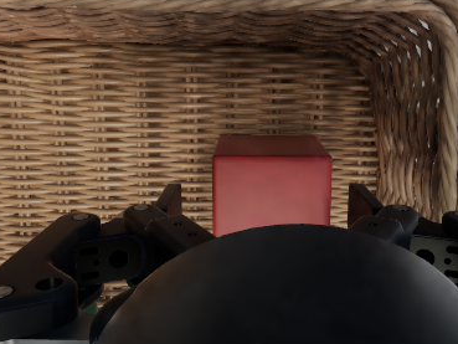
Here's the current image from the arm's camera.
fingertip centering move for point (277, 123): Right by 0.8cm, up by 3.0cm
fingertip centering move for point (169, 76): Left by 4.7cm, up by 5.4cm
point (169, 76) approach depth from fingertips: 3.3cm
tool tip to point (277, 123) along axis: 3.3cm
